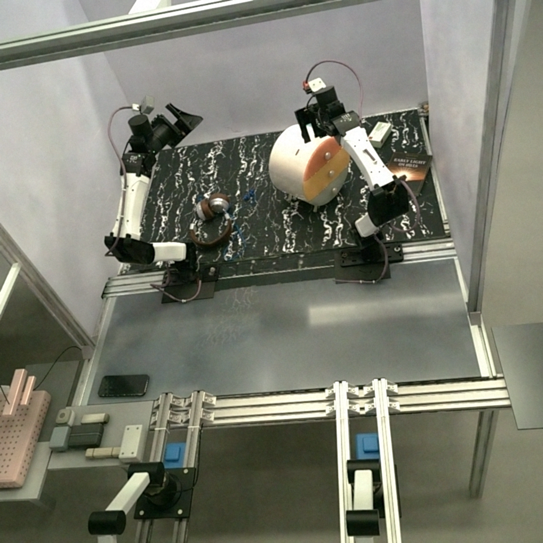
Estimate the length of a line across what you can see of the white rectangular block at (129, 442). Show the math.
Actual size ≈ 5.8 cm
Endpoints: (122, 441), (143, 445)
Size in pixels = √((143 - 122)² + (445 - 441)²) = 21 px
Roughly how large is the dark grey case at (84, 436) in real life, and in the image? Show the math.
Actual size ≈ 9.5 cm
Endpoints: (69, 437), (102, 435)
Size in pixels = √((102 - 69)² + (437 - 435)²) = 33 px
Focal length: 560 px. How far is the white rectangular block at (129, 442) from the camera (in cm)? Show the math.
Distance from the camera = focal length · actual size / size in pixels = 560 · 5.8 / 21 = 154.7 cm
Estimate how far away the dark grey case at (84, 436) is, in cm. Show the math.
Distance from the camera = focal length · actual size / size in pixels = 560 · 9.5 / 33 = 161.2 cm
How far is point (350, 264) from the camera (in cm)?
179.1
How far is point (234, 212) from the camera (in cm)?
208.6
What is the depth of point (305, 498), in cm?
211.0
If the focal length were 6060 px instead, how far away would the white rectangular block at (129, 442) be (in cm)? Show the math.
Distance from the camera = focal length · actual size / size in pixels = 6060 · 5.8 / 21 = 1673.7 cm
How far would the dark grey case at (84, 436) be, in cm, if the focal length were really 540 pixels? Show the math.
Distance from the camera = focal length · actual size / size in pixels = 540 · 9.5 / 33 = 155.5 cm
